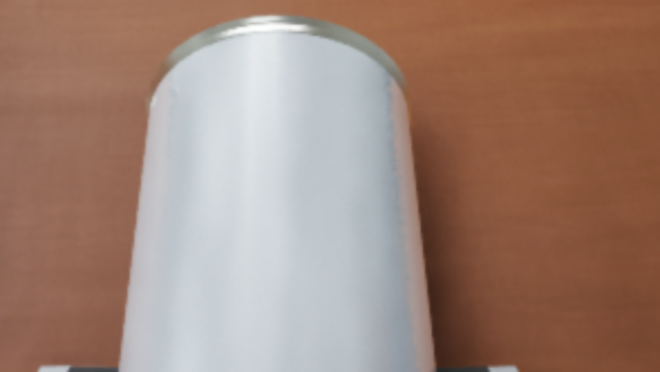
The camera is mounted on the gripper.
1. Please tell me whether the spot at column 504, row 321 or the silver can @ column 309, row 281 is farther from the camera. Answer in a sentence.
I'd go with the spot at column 504, row 321.
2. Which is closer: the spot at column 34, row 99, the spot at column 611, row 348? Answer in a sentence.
The spot at column 611, row 348 is closer to the camera.
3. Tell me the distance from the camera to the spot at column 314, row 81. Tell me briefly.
171 millimeters, roughly.
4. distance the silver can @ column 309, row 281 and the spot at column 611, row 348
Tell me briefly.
83 millimeters or so.
